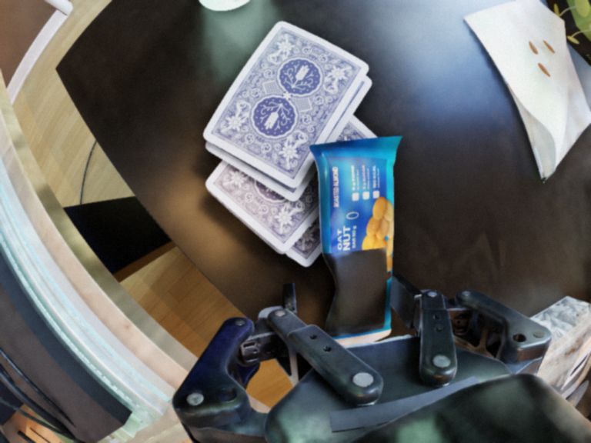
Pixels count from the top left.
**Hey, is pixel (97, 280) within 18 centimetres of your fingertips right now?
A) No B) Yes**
A

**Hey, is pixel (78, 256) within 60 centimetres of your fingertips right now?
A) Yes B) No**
A

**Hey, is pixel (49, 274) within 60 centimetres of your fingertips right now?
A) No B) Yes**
B

